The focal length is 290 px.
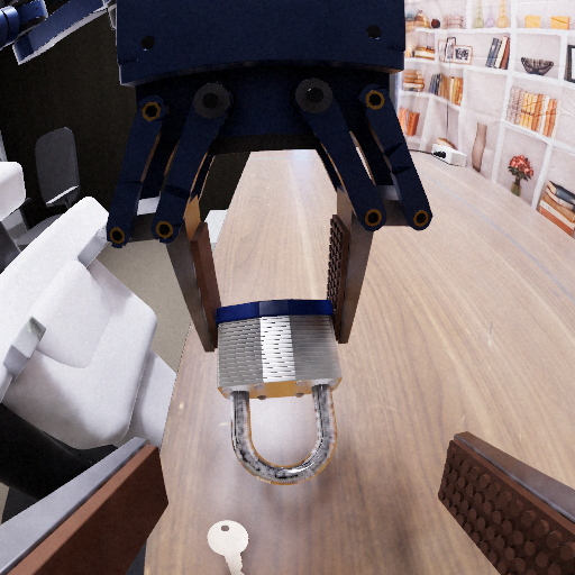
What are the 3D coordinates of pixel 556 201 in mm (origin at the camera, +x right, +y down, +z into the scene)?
(641, -205, 447)

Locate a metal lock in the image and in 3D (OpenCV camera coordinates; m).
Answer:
(289, 331), at (0.001, 0.018, 0.113)

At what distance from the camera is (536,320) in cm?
22.7

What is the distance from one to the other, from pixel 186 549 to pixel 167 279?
184.3 centimetres

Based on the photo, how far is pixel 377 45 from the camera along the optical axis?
5.6 cm

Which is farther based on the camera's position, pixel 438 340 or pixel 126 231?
pixel 438 340

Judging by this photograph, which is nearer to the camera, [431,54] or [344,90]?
[344,90]

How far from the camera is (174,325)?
1.45 meters

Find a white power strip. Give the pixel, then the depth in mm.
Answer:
(452, 160), 790 mm

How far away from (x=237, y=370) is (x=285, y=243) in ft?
0.85

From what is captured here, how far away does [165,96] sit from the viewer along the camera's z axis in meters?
0.07

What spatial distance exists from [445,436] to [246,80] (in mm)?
212

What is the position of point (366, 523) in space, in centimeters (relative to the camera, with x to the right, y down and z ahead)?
(4.3, 12.7, 11.3)

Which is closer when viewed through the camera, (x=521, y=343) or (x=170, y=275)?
(x=521, y=343)

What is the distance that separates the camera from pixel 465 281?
284 millimetres

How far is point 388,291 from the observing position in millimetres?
272

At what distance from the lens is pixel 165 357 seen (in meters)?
1.27

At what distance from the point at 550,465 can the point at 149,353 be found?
633 mm

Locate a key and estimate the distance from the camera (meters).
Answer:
(230, 549), 0.101 meters

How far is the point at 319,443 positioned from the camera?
3.77 inches
